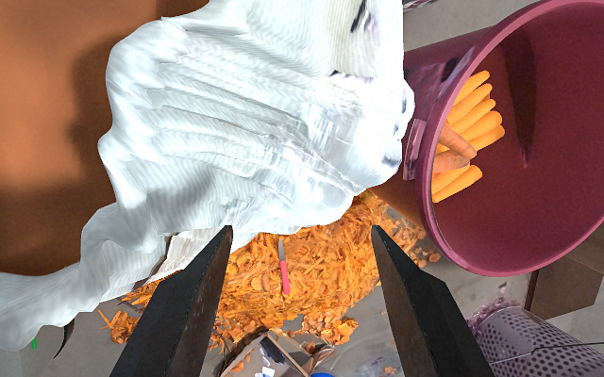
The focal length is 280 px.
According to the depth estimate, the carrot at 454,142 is 602mm from the camera.
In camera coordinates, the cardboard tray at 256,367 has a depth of 1070mm.
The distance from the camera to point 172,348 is 62mm.
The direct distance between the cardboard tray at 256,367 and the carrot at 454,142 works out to 1042mm.
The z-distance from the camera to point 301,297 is 819mm.
